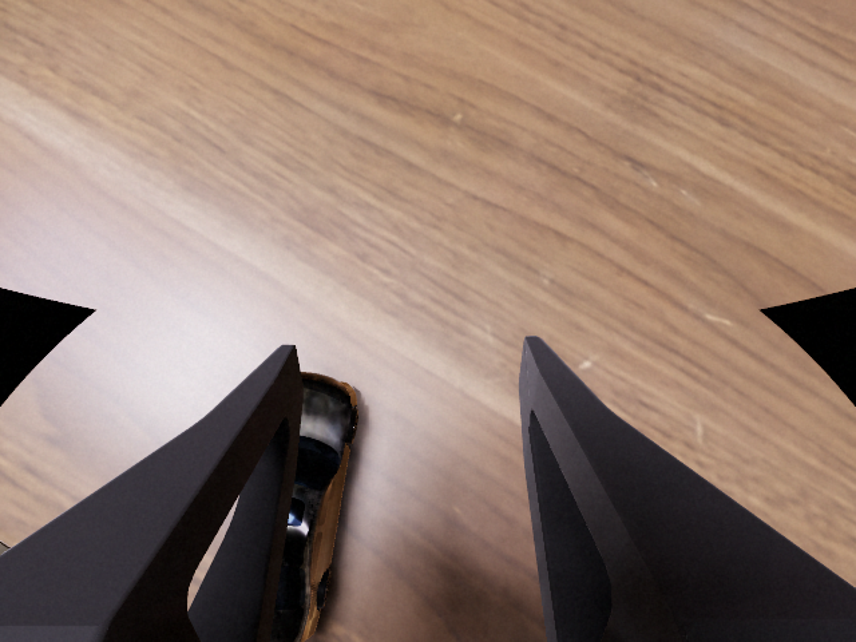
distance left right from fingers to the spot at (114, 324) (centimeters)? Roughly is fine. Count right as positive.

-9

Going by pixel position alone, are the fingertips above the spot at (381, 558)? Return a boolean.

true

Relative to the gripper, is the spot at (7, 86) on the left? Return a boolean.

true

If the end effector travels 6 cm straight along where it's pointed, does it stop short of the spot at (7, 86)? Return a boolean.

true

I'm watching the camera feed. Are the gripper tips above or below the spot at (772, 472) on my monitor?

above

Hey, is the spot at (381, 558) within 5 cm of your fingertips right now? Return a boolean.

false

